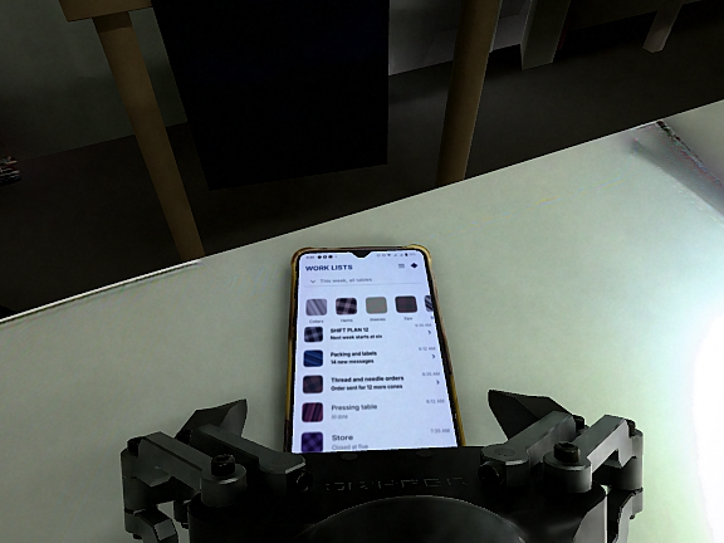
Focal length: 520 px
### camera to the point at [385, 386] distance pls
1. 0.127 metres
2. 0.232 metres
2. 0.232 metres

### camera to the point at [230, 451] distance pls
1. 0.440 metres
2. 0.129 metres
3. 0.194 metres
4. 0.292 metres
2. 0.129 metres

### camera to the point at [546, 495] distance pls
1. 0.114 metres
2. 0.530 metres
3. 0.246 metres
1. 0.114 metres

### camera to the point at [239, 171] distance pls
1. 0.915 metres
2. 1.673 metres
1. 0.915 metres

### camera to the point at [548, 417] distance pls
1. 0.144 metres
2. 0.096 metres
1. 0.144 metres

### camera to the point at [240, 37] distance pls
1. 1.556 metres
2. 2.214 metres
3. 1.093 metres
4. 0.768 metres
4. 0.768 metres

